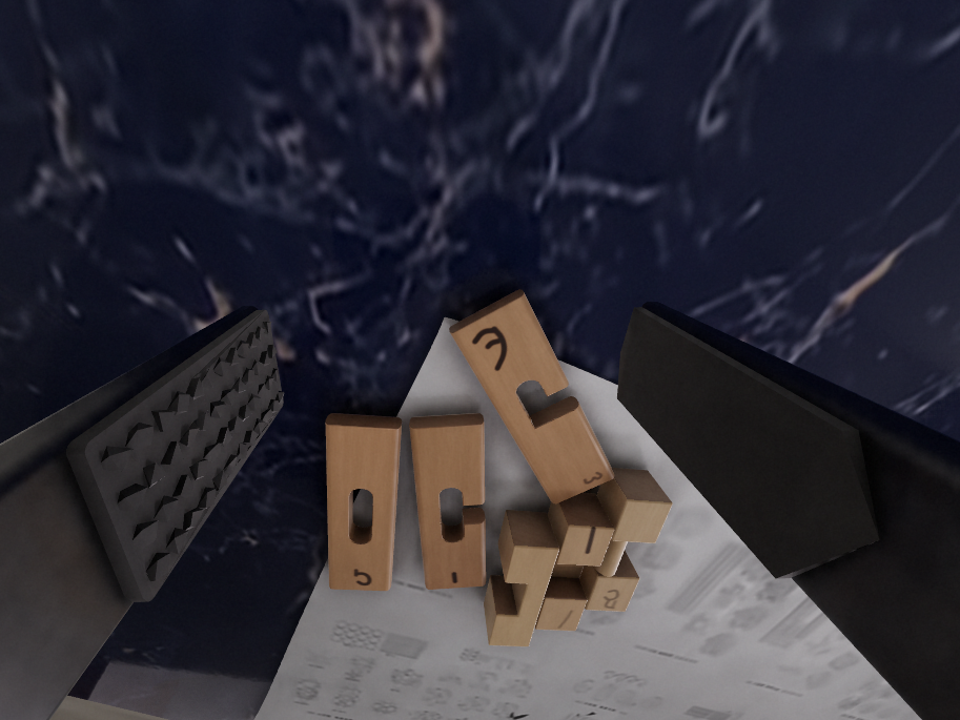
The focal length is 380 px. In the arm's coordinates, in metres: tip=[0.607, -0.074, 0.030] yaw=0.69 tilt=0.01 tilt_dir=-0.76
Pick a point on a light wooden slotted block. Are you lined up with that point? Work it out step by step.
Light wooden slotted block: at (372, 466)
Where the gripper would land: (445, 297)
Gap right in the image ≈ -0.029 m
Gap up in the image ≈ -0.065 m
Image right, in the arm's axes = (cos(yaw), sin(yaw)) = (cos(0.69), sin(0.69)) = (0.771, 0.637)
Image up, in the arm's axes = (-sin(yaw), cos(yaw)) = (-0.637, 0.771)
Move = gap right × image right + gap up × image up = -0.029 × (0.771, 0.637) + (-0.065) × (-0.637, 0.771) = (0.019, -0.069) m
New position = tip + move = (0.607, -0.074) + (0.019, -0.069) = (0.626, -0.143) m
Length of the move = √(0.019² + (-0.069)²) = 0.072 m
Lined up (within 0.02 m)? 0.072 ≥ 0.02, so no
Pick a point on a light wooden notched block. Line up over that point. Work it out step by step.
Light wooden notched block: at (556, 445)
Where the gripper would land: (445, 297)
Gap right in the image ≈ 0.044 m
Gap up in the image ≈ -0.057 m
Image right, in the arm's axes = (cos(yaw), sin(yaw)) = (cos(0.69), sin(0.69)) = (0.771, 0.637)
Image up, in the arm's axes = (-sin(yaw), cos(yaw)) = (-0.637, 0.771)
Move = gap right × image right + gap up × image up = 0.044 × (0.771, 0.637) + (-0.057) × (-0.637, 0.771) = (0.070, -0.016) m
New position = tip + move = (0.607, -0.074) + (0.070, -0.016) = (0.677, -0.090) m
Length of the move = √(0.070² + (-0.016)²) = 0.072 m
Lined up already (within 0.02 m)? 0.072 ≥ 0.02, so no
